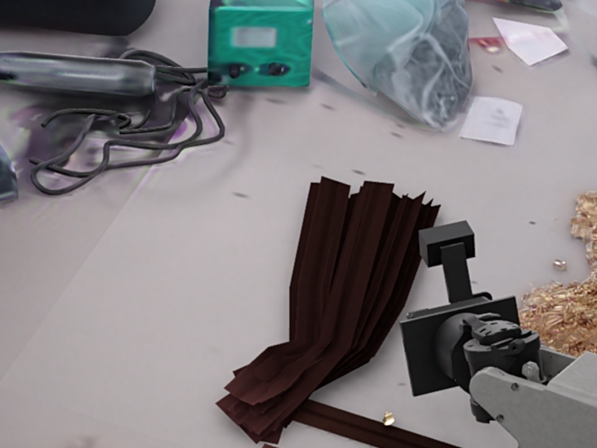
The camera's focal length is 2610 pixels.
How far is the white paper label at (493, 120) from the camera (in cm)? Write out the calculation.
True size ≈ 5.2 cm
Edges: (468, 114), (517, 126)
Size in the image = √((517 - 468)² + (126 - 114)²) = 50 px
Distance from the camera = focal length · true size / size in the image = 2610 · 5.2 / 50 = 271.4 cm
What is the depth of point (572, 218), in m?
2.502
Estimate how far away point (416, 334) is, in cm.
219.5
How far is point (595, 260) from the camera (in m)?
2.461
